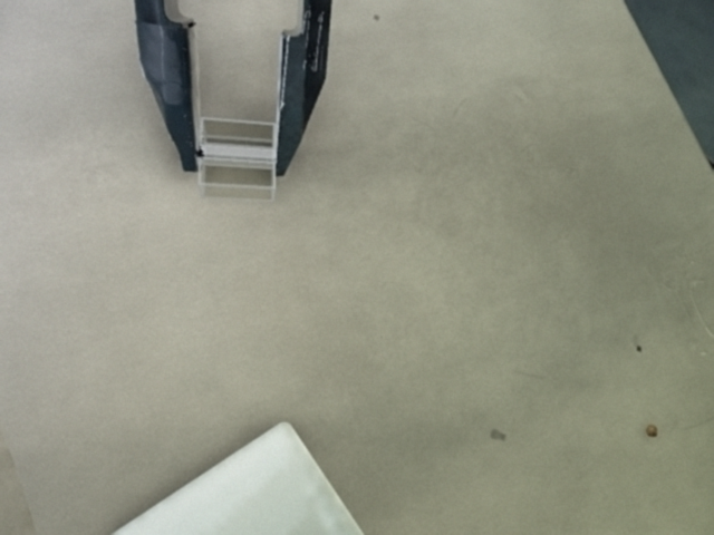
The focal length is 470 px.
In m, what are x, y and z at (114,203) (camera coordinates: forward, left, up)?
(0.183, 0.095, 0.025)

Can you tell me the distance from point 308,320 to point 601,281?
0.142 metres

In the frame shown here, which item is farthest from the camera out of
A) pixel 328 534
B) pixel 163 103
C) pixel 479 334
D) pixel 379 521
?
pixel 479 334

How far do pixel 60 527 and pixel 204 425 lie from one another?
0.055 metres

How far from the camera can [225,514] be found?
0.326 ft

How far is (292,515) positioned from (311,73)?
143mm

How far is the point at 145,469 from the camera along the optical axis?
0.548ft

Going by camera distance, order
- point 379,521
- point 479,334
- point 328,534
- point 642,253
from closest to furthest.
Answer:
point 328,534 → point 379,521 → point 479,334 → point 642,253

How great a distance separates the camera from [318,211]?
0.658 feet

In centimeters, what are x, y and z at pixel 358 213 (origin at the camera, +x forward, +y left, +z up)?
(20.4, -0.1, 2.4)

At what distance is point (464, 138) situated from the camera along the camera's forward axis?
224 mm

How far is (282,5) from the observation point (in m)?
0.217

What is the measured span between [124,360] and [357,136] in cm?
13.3

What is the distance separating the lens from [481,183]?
221 mm

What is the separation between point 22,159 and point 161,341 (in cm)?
8.8

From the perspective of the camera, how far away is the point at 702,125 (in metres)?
1.340

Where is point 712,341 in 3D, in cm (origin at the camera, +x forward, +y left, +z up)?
(23.1, -17.5, -3.6)

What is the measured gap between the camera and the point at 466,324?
0.205m

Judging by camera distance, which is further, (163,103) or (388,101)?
(388,101)

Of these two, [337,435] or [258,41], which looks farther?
[258,41]

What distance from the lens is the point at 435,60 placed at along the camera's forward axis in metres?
0.229

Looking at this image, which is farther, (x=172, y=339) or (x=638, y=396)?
(x=638, y=396)

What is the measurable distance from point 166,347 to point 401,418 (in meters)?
0.096
